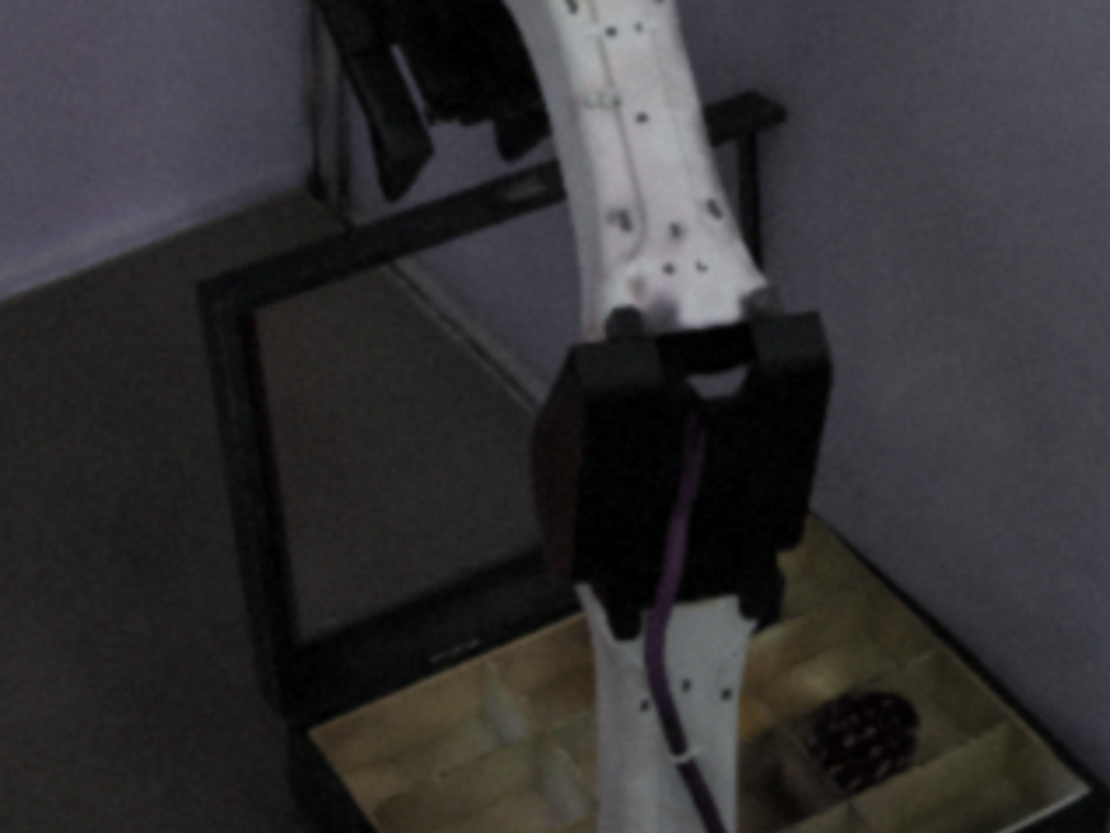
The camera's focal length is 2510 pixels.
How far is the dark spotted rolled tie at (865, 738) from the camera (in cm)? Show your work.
Actual size ≈ 4.7 cm
Edge pixels: (845, 697), (887, 780)
Apparent size = √((887 - 845)² + (780 - 697)²) = 93 px
Distance from the camera = focal length × actual size / apparent size = 2510 × 4.7 / 93 = 126.8 cm
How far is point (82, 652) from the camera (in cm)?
139.9
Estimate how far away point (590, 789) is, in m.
1.262
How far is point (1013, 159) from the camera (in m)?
1.166
